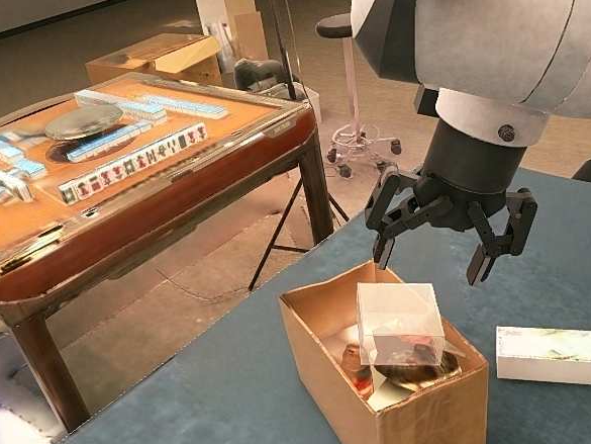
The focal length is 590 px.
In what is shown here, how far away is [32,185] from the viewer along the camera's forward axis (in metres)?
1.546

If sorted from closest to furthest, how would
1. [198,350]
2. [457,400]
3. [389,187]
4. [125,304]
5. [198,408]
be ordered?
[389,187] → [457,400] → [198,408] → [198,350] → [125,304]

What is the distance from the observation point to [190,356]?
888 millimetres

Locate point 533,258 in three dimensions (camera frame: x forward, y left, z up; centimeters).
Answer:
(95.9, -38.9, -5.9)

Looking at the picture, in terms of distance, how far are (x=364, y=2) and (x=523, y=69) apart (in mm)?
97

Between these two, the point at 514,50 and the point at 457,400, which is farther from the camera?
the point at 457,400

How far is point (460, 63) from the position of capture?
0.333 m

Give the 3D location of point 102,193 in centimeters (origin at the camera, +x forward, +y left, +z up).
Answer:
(143.9, 46.8, 6.8)

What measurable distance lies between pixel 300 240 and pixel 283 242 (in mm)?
74

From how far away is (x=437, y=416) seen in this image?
593 millimetres

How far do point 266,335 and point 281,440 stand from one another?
198 millimetres

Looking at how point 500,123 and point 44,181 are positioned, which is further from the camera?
point 44,181

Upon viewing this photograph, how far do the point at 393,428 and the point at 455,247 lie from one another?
50.5cm

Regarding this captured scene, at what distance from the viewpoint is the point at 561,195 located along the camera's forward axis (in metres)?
1.105

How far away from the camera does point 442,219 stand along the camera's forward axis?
0.526 metres

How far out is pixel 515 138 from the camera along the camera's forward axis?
44.5 cm

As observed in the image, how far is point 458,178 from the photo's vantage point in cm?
47.7
